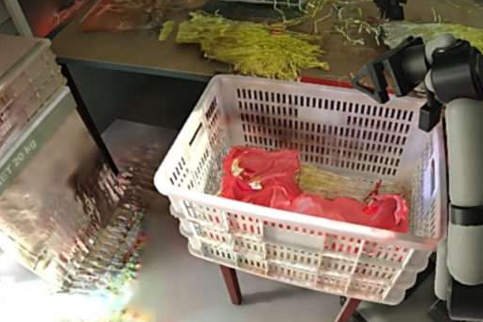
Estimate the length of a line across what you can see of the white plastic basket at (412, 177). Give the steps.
Actual size: about 52.4 cm
Edge pixels: (288, 283), (319, 85)
Size in the image = sqrt((319 - 288)^2 + (283 - 85)^2) = 200 px
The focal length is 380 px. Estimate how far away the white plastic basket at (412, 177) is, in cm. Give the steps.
Depth = focal length * actual size / size in the image = 380 * 52.4 / 200 = 99.6 cm
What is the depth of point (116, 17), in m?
1.347
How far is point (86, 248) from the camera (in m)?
1.683
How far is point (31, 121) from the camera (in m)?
1.237
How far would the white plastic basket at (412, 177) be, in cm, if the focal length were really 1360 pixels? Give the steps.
Depth = focal length * actual size / size in the image = 1360 * 52.4 / 200 = 356.3 cm
